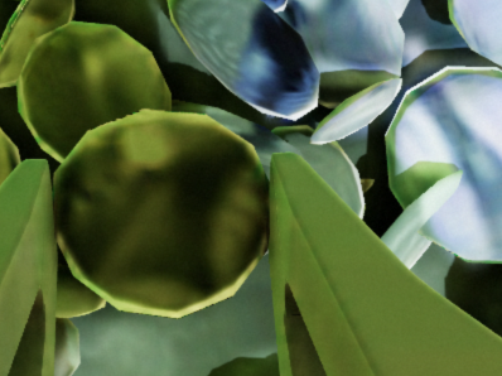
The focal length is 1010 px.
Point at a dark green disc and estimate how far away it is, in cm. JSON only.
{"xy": [194, 222], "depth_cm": 11.8}
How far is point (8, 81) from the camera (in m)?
0.153
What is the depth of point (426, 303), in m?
0.077
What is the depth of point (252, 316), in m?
0.157
